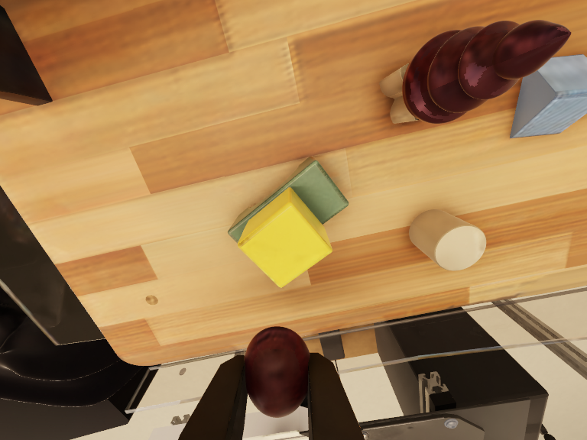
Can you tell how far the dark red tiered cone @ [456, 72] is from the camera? About 0.077 metres
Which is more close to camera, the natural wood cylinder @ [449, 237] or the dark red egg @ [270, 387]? The dark red egg
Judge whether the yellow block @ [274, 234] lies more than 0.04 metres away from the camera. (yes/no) Yes
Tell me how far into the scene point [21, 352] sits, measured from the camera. About 0.219 metres
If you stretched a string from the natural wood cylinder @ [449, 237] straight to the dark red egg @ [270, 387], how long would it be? About 0.116 metres
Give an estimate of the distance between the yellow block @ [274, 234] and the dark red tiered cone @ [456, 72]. About 0.085 metres
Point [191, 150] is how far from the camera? About 0.134 metres
